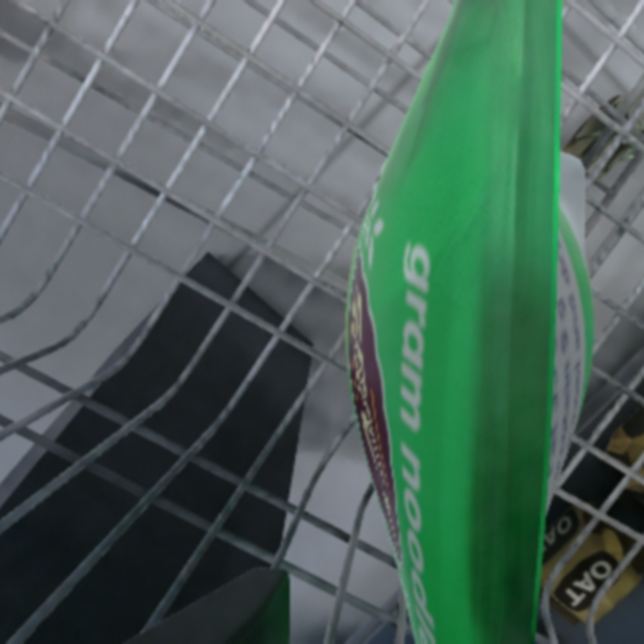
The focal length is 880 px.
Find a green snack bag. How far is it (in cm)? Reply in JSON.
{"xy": [473, 455], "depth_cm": 14.2}
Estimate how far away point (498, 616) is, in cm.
13.1
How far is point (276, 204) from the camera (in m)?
0.86
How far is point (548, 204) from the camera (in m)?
0.10
